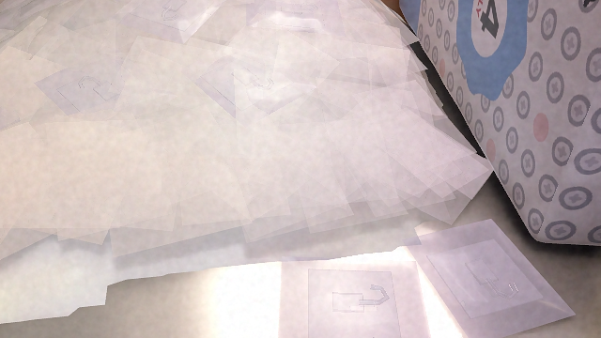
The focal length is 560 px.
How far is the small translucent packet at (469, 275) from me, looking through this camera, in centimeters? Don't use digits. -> twenty-six centimetres
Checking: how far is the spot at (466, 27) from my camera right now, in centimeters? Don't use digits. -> thirty-six centimetres
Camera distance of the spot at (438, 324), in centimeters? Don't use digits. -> twenty-five centimetres
